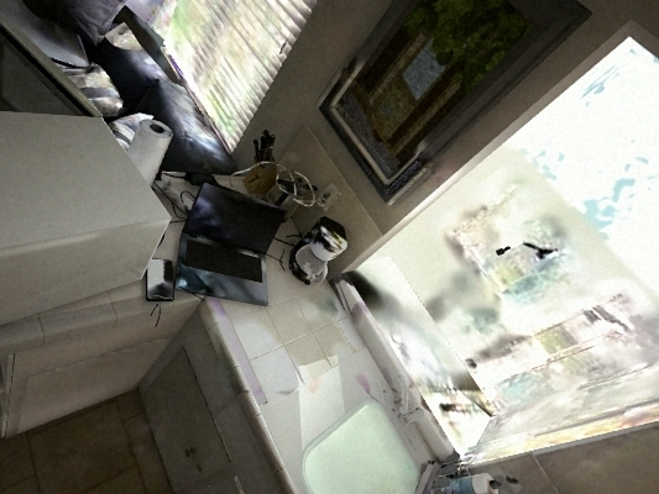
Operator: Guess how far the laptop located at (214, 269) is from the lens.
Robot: 115.0 centimetres.
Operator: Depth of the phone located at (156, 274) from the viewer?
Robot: 101.6 centimetres.
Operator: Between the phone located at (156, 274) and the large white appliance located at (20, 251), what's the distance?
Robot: 43.8 centimetres.
